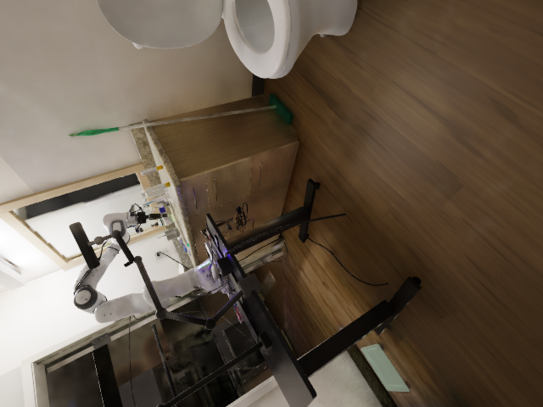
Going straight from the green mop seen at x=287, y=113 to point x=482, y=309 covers 5 ft.
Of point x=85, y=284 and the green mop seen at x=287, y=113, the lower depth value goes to point x=85, y=284.
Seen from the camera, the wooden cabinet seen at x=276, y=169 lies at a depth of 6 ft.
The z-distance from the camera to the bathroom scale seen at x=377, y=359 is 6 ft.
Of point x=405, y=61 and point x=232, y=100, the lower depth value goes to point x=405, y=61.
